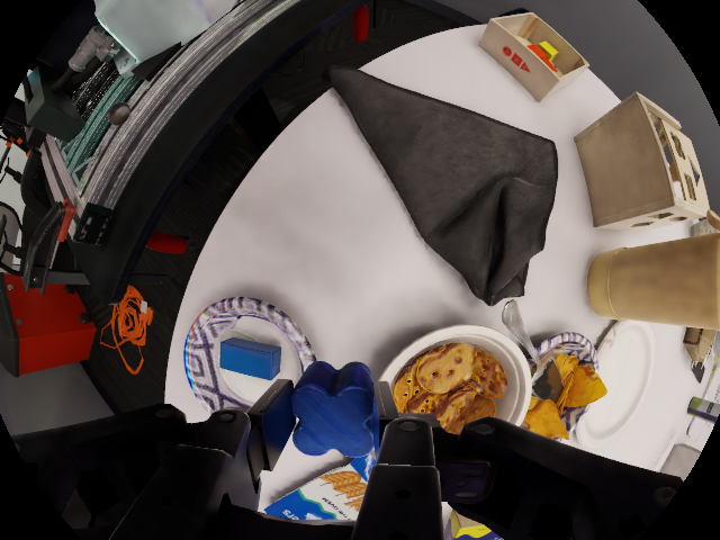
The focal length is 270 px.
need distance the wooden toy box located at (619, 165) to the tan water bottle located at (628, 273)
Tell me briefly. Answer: About 13.4cm apart.
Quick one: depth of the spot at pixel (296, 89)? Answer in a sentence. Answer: That's 105.9cm.
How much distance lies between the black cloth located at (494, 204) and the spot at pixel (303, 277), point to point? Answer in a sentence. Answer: I'd say 20.5cm.
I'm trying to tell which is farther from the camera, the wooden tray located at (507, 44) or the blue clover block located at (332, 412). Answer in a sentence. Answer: The wooden tray, it's more distant.
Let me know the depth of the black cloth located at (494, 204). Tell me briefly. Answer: Depth: 23.1cm.
